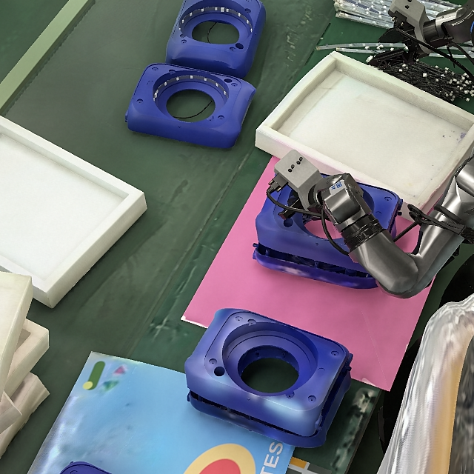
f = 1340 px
<question>What distance is the blue housing located at column 226, row 89 from the camera at (feet)?</question>
<answer>around 8.6ft</answer>
<question>What's the actual width of the blue housing located at column 226, row 89 (feet)?</question>
<answer>around 0.7ft</answer>
